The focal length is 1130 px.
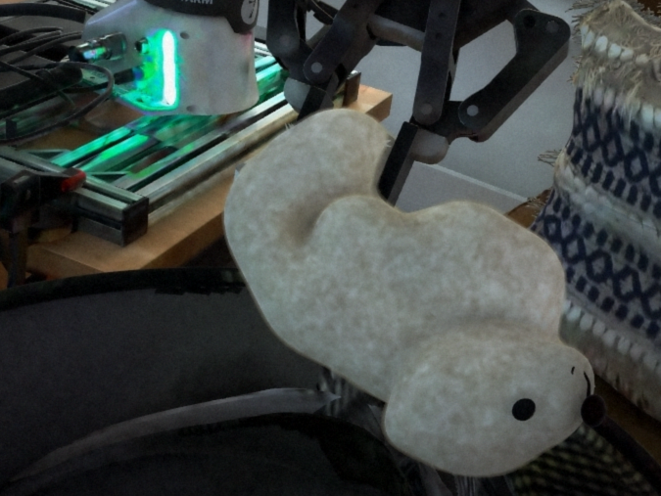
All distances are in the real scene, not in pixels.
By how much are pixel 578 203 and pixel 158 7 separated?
578 mm

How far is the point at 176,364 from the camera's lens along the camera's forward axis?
62.3 cm

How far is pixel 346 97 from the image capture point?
1.42m

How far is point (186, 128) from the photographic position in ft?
4.08

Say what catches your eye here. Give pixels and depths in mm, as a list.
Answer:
- white plush bear (456, 380): 388 mm

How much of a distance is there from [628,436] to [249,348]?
0.21 metres

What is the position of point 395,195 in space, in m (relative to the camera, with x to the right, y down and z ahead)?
(0.028, -0.023, 0.482)

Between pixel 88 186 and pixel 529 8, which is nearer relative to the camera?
pixel 529 8

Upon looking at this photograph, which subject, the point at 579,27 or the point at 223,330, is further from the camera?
the point at 579,27

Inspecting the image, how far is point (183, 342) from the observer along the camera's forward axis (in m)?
0.62

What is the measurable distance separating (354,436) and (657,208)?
0.81 m

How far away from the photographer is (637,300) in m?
1.36

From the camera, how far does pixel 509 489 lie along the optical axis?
23.56 inches

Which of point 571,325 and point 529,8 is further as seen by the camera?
point 571,325

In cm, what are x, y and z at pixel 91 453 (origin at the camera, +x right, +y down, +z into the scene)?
(-12.8, 11.0, 60.9)

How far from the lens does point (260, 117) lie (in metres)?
1.29

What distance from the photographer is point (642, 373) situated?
135.3 cm

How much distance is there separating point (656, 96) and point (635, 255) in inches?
7.59
